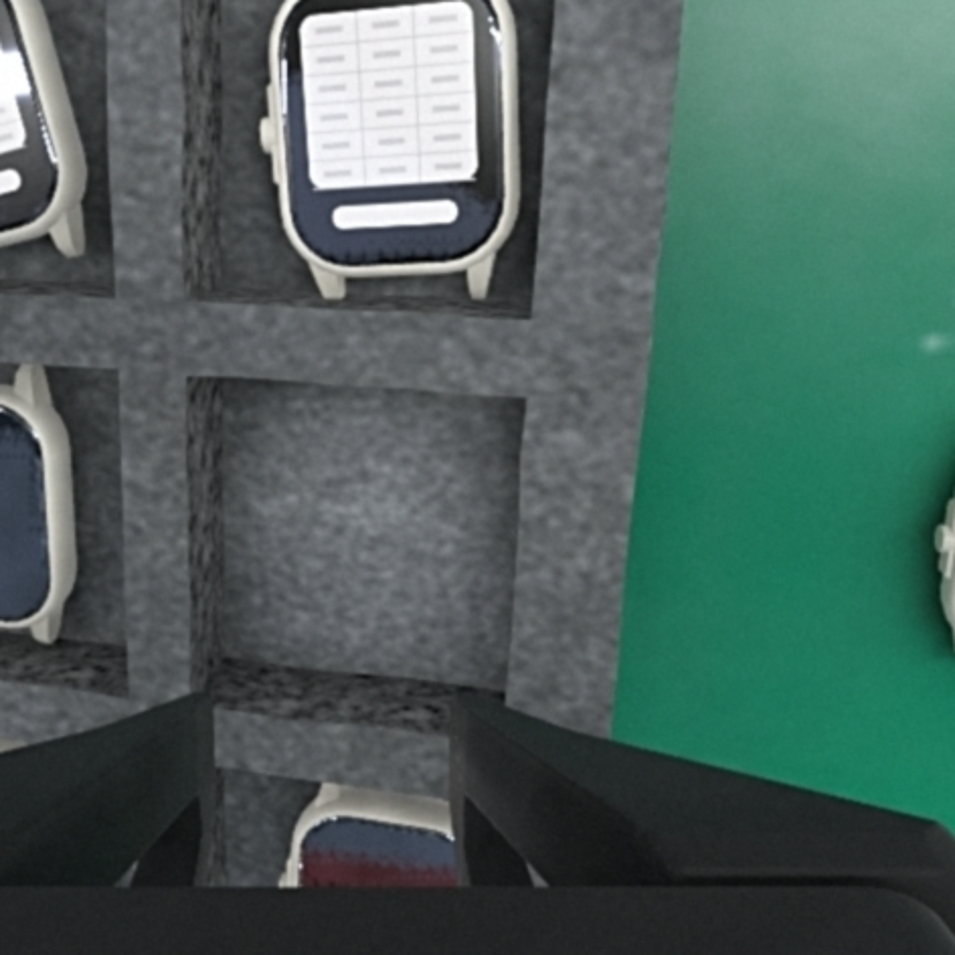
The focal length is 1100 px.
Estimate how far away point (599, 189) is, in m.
0.162
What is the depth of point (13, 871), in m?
0.062
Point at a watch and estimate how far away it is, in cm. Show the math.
Position in the image: (369, 67)
Edges: (263, 117), (517, 112)
Apparent size = √((517 - 263)² + (117 - 112)²) = 254 px
Real size ≈ 4.1 cm
Depth = focal length · real size / apparent size = 1100 · 4.1 / 254 = 17.8 cm
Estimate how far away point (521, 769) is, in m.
0.094
